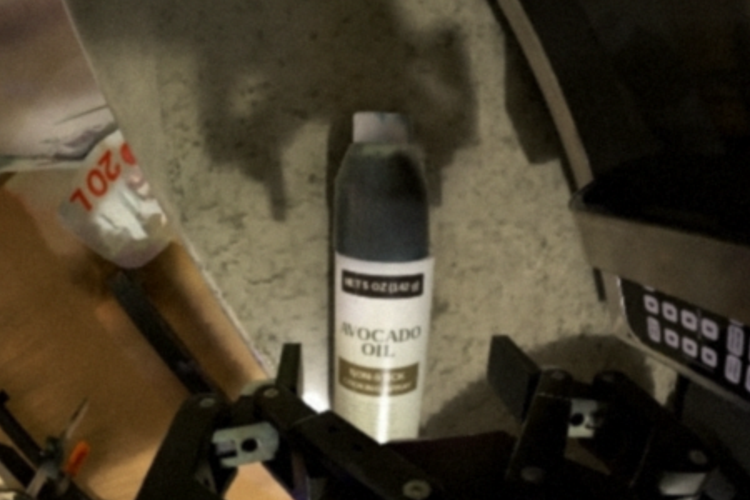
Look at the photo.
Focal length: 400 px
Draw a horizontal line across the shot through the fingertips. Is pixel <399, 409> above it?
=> No.
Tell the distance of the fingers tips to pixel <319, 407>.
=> The distance from the fingertips to pixel <319, 407> is 10.4 centimeters.
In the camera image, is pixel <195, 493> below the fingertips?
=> Yes.
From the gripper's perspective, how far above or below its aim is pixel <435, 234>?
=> Viewed through the wrist-mounted camera, pixel <435, 234> is displaced vertically from the gripper's boresight by 4.1 centimeters up.
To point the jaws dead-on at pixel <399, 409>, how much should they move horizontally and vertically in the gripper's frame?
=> You point straight at pixel <399, 409> after moving 0.8 centimeters to the right and 4.3 centimeters down.
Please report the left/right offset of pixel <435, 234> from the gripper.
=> To be in line with pixel <435, 234>, the fingertips should slide 3.6 centimeters to the right.
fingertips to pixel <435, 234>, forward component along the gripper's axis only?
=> Along the tool axis, pixel <435, 234> sits beyond the tool tip by 7.4 centimeters.
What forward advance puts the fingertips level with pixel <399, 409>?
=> Ignoring sideways offset, pixel <399, 409> is ahead of the fingertips along the gripper's pointing direction by 2.1 centimeters.
